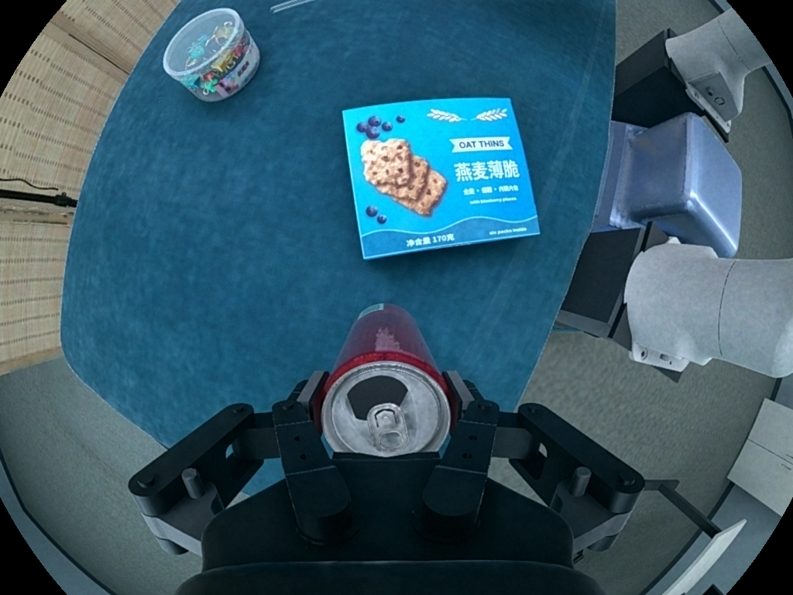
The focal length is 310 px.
Centering the claw on the blue cookie box at pixel 460,173 means moving it 6.4 centimetres right and 13.9 centimetres up.
Projected onto the approach axis, the distance from the fingertips to the clear tub at pixel 229,80 comes to 13.7 centimetres.
Aiming the tool tip at the clear tub at pixel 229,80 without moving forward requires 17.3 centimetres left and 27.0 centimetres up.
The depth at the blue cookie box at pixel 460,173 is 24.3 centimetres.
